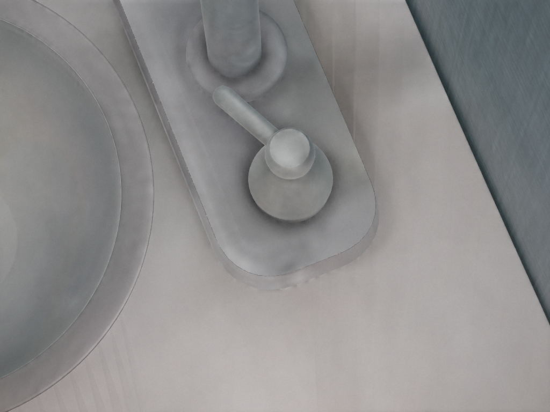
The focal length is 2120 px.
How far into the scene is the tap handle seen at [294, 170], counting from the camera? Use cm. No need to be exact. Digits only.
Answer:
67
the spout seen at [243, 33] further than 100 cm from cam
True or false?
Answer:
False.
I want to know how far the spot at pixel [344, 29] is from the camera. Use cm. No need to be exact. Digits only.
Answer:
74
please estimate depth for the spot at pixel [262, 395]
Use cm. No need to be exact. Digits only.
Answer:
71
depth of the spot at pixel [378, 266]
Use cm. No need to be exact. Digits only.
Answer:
72
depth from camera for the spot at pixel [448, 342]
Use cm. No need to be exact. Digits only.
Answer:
71
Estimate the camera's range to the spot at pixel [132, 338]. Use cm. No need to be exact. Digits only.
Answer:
72
